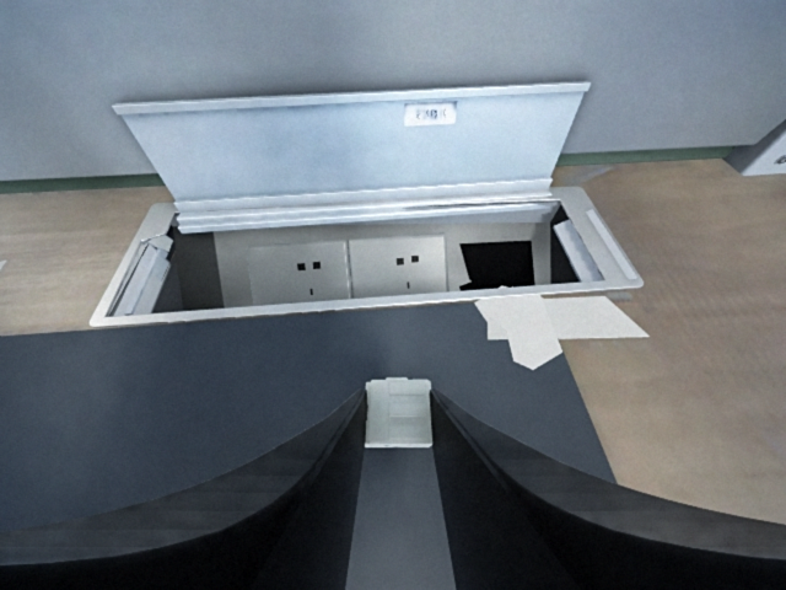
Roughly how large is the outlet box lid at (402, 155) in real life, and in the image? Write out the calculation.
Real size ≈ 30.6 cm
Opposite edges: (154, 168), (562, 148)
Size in the image = √((562 − 154)² + (168 − 148)²) = 408 px
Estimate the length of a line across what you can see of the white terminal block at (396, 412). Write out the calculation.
Real size ≈ 2.3 cm
Opposite edges: (367, 412), (429, 412)
Size in the image = 429 − 367 = 62 px
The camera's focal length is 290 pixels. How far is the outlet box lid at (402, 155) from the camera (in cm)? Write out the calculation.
Distance from the camera = focal length × real size ÷ size in the image = 290 × 30.6 ÷ 408 = 21.8 cm
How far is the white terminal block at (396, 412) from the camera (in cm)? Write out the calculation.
Distance from the camera = focal length × real size ÷ size in the image = 290 × 2.3 ÷ 62 = 10.8 cm
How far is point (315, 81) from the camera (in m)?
0.191
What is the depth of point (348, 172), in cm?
23.0
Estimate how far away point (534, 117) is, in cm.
21.1
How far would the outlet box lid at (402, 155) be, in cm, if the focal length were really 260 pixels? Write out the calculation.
Distance from the camera = focal length × real size ÷ size in the image = 260 × 30.6 ÷ 408 = 19.5 cm
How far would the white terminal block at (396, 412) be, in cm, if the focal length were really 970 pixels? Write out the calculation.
Distance from the camera = focal length × real size ÷ size in the image = 970 × 2.3 ÷ 62 = 36.0 cm
